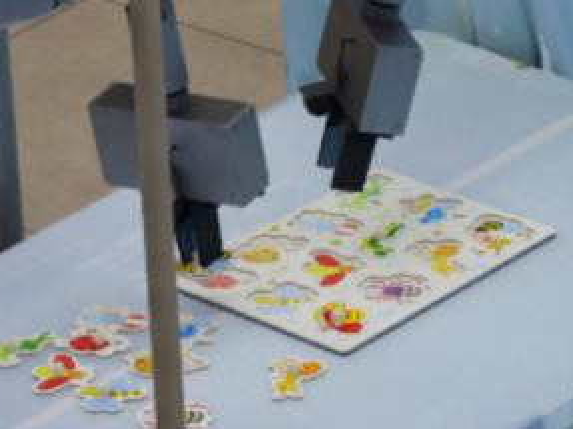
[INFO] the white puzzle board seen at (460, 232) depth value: 4.49 m.
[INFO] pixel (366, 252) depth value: 4.46 m.
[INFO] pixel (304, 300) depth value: 4.39 m.
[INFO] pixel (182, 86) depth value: 4.26 m.
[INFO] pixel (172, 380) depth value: 3.56 m.
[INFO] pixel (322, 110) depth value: 4.41 m.
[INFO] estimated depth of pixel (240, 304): 4.38 m.
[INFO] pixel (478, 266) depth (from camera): 4.43 m.
